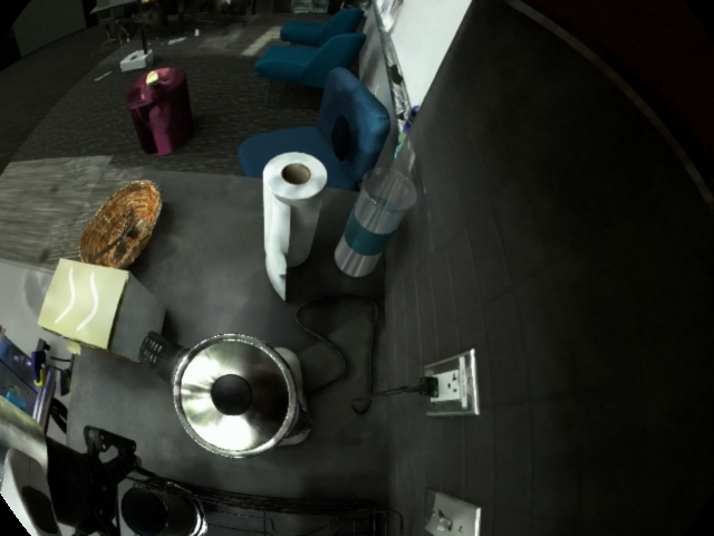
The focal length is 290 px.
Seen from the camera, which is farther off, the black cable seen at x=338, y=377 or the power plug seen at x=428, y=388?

black cable

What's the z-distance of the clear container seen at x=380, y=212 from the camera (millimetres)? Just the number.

402

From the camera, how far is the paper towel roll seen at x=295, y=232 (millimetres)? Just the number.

444

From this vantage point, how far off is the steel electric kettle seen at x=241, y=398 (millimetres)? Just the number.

221

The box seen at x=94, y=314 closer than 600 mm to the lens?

Yep

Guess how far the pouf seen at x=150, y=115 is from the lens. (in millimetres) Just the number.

1311

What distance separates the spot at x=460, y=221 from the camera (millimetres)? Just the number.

327

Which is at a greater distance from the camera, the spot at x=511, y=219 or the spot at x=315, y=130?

spot at x=315, y=130

